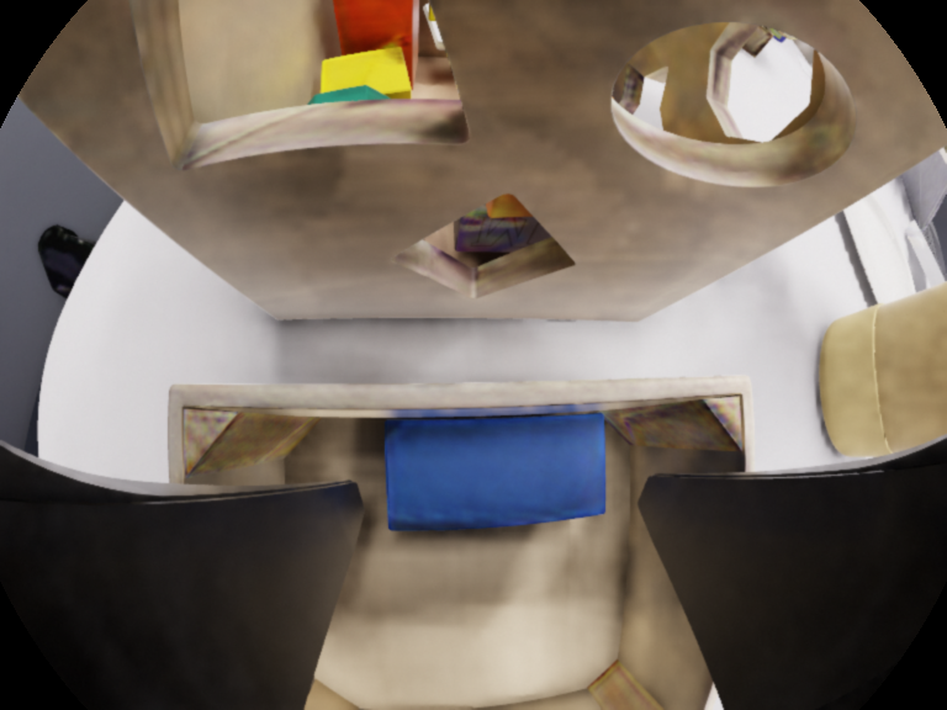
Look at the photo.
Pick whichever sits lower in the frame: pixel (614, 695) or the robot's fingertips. pixel (614, 695)
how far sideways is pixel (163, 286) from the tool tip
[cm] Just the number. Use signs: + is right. -14.4
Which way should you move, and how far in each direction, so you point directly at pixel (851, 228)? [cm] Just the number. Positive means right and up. 30.8, 9.0
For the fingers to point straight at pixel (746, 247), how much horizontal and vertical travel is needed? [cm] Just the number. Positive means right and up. 5.6, 6.4
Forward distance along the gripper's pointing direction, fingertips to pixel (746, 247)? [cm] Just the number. 0.9
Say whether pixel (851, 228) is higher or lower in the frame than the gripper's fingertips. higher
